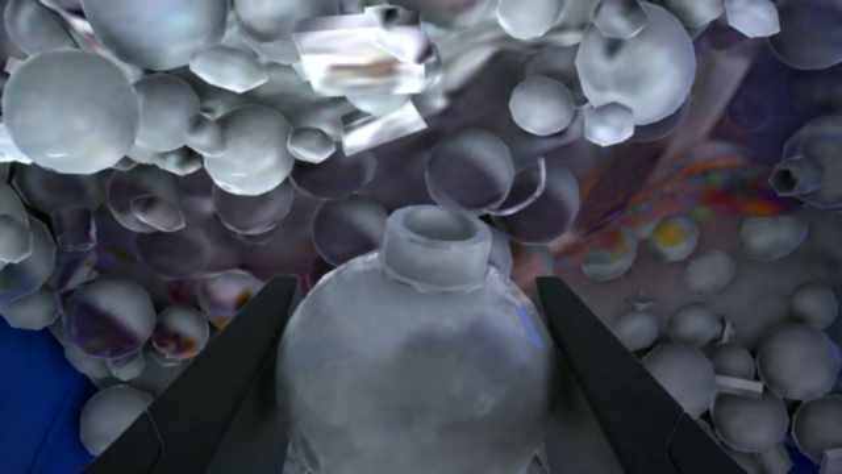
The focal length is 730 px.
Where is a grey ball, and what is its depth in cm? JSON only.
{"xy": [411, 365], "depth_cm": 8.4}
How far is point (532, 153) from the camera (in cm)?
26.3
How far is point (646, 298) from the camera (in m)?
0.328
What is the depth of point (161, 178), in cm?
26.4
